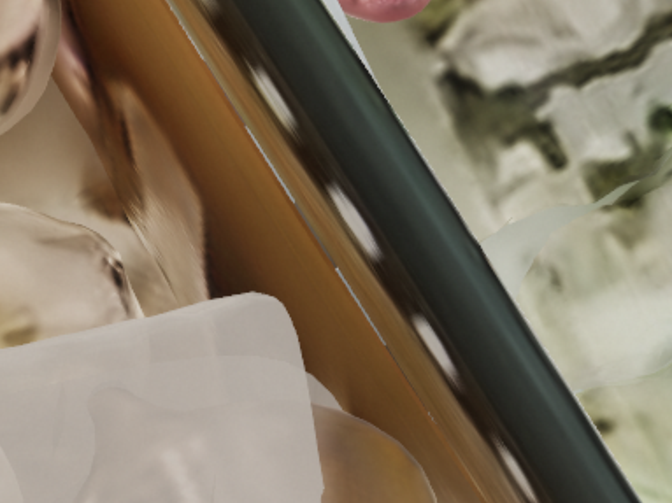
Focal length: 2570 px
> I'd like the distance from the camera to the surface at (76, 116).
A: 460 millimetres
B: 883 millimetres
A
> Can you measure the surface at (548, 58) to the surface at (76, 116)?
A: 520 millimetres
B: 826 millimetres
A
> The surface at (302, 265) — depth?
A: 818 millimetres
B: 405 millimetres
B
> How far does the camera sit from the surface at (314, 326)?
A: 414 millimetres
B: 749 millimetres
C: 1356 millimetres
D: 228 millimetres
A
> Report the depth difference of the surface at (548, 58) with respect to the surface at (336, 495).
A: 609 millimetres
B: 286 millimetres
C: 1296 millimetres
A
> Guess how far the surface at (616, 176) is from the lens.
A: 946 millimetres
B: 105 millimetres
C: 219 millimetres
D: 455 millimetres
A
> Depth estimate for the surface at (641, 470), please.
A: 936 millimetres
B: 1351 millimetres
A
